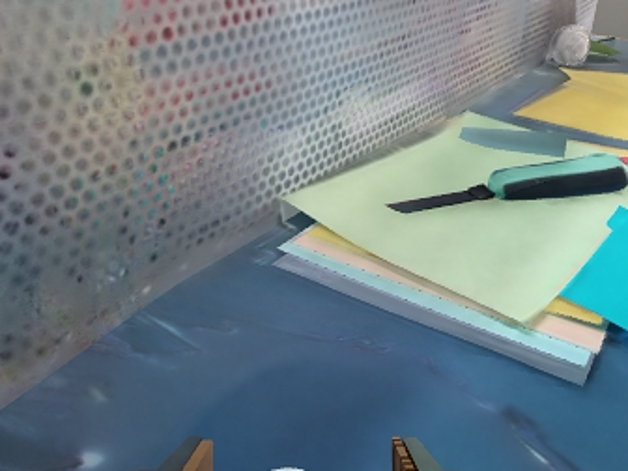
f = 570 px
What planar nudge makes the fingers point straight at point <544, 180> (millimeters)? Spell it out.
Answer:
One hundred ninety-four millimetres to the right, one hundred twenty-six millimetres up.
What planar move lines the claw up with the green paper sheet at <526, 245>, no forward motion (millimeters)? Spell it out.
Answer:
One hundred fifty-eight millimetres to the right, seventy millimetres up.
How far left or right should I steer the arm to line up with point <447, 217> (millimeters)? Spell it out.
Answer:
One hundred eight millimetres to the right.
